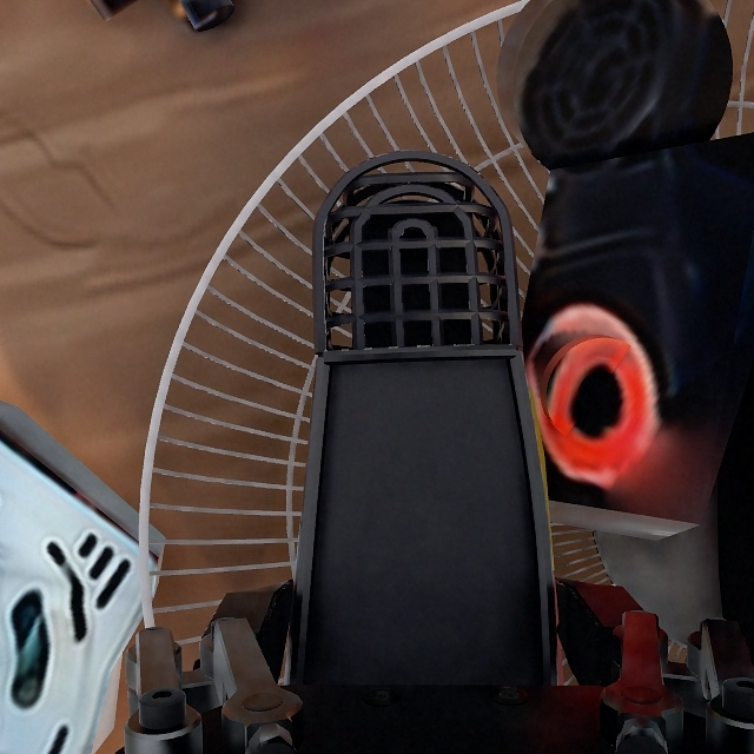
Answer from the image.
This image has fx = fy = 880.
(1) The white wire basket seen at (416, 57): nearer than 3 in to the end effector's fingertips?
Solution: no
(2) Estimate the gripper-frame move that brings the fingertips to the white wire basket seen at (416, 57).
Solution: right by 0.1 in, up by 6.1 in, forward by 2.6 in
